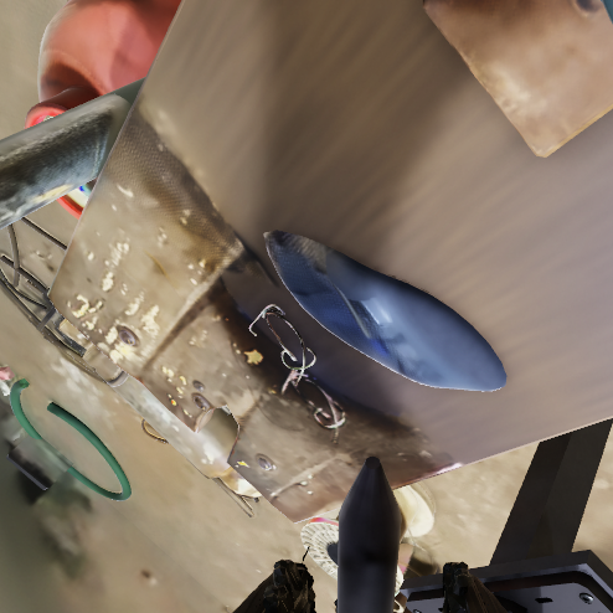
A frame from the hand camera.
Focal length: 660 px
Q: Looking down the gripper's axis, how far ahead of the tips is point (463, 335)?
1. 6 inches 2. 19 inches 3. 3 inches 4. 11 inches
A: 4
